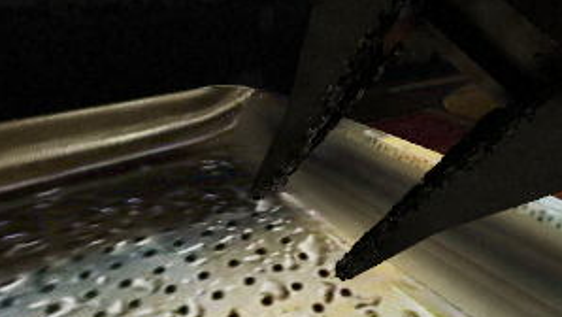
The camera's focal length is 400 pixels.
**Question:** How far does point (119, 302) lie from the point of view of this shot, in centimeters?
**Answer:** 16.7

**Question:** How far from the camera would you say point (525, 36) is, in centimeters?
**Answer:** 8.9

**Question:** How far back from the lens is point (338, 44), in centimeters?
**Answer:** 10.1

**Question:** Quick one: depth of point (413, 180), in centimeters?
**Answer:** 19.5

